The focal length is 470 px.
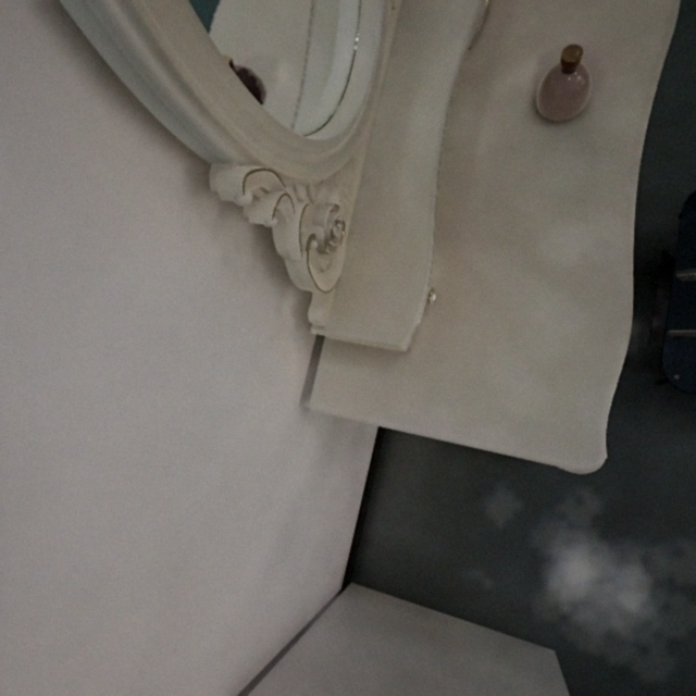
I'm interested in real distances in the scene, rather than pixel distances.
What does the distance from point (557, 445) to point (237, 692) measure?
26.80 inches

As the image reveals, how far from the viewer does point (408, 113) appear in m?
0.762

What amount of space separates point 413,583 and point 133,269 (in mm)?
1319

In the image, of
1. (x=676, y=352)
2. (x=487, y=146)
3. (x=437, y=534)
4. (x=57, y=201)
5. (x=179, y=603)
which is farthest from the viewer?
(x=437, y=534)

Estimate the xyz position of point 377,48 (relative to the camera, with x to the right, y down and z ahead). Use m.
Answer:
(0.044, -0.439, 0.691)

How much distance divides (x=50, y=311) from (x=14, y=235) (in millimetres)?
59

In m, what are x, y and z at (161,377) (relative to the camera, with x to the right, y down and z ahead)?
(-0.189, 0.030, 0.478)

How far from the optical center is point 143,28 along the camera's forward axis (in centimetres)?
30.6

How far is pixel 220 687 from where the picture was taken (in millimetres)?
744

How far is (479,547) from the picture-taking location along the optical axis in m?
1.380

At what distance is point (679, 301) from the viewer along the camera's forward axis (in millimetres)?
1134

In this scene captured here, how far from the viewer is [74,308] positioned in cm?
36.8

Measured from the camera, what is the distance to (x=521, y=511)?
4.482 ft

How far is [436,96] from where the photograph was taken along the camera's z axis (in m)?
0.754

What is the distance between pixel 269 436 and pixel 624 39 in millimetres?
867

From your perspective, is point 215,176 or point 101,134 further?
point 215,176

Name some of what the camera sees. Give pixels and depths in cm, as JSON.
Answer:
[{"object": "small pink bottle", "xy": [567, 88], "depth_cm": 72.4}]

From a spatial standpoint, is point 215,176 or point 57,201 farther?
point 215,176
